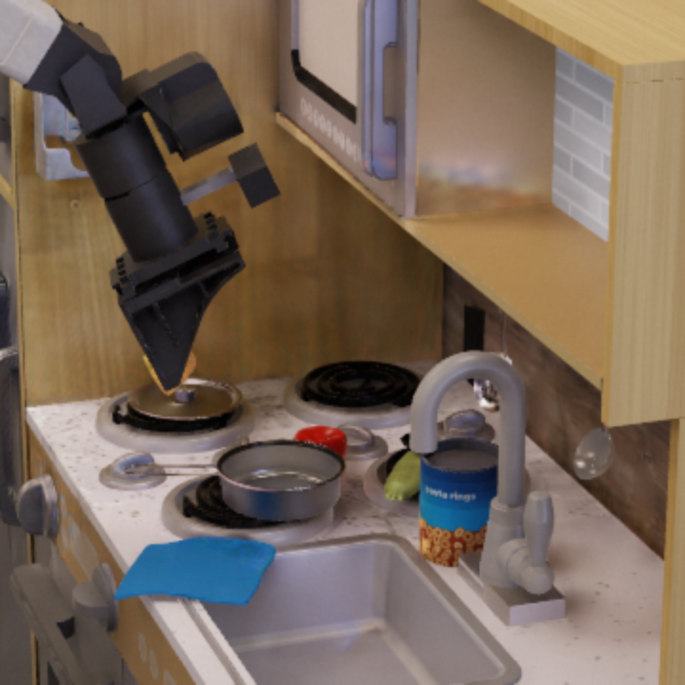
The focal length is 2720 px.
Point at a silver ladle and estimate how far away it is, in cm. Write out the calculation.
Position in the image: (588, 463)
Opposite edges: (574, 473), (610, 437)
Size in pixels = sqrt((610 - 574)**2 + (473 - 437)**2) = 51 px
True size ~ 3.8 cm
Depth = focal length * true size / size in pixels = 2720 * 3.8 / 51 = 202.7 cm
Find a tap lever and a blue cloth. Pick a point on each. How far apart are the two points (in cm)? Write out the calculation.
Tap lever: at (543, 531), depth ~ 191.7 cm
Blue cloth: at (231, 560), depth ~ 203.5 cm
Gap across the image ~ 23.0 cm
Depth gap = 203.5 - 191.7 = 11.8 cm
Straight-line distance = sqrt(gap across the image**2 + depth gap**2) = sqrt(23.0**2 + 11.8**2) = 25.9 cm
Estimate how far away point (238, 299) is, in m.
2.374
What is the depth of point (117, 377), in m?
2.358
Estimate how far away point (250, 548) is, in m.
2.050
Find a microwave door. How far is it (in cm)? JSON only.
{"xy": [330, 40], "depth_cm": 220.2}
